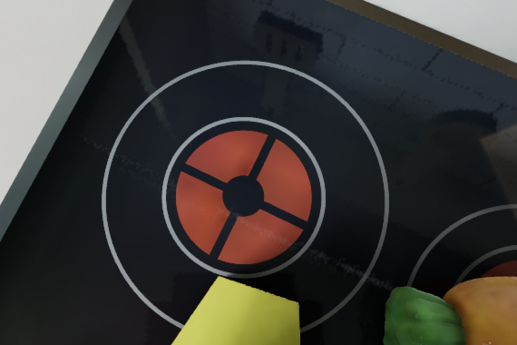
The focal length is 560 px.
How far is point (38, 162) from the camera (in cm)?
21.8
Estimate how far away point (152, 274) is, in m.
0.21
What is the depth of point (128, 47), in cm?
22.4
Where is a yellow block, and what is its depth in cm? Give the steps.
Location: (241, 341)
Edges: (174, 340), (300, 340)
Span in the image = 300 - 174 = 126 px
Real span ~ 3.6 cm
Distance = focal length * real span / span in the image = 560 * 3.6 / 126 = 16.0 cm
